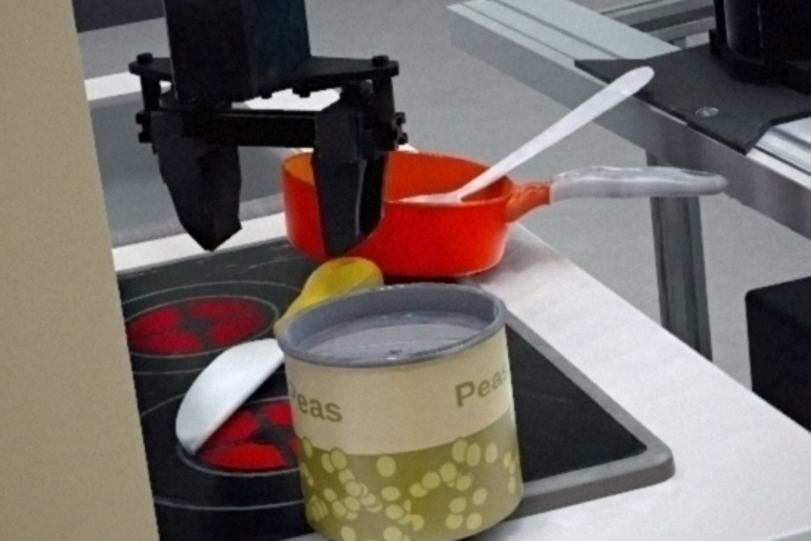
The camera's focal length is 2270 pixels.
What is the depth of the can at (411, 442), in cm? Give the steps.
Actual size ≈ 6.1 cm
Opposite edges: (298, 457), (516, 429)
Size in the image = √((516 - 298)² + (457 - 429)²) = 220 px
Distance = focal length × actual size / size in the image = 2270 × 6.1 / 220 = 62.9 cm
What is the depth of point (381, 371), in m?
0.602
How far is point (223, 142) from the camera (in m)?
0.768
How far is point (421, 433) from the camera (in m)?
0.607
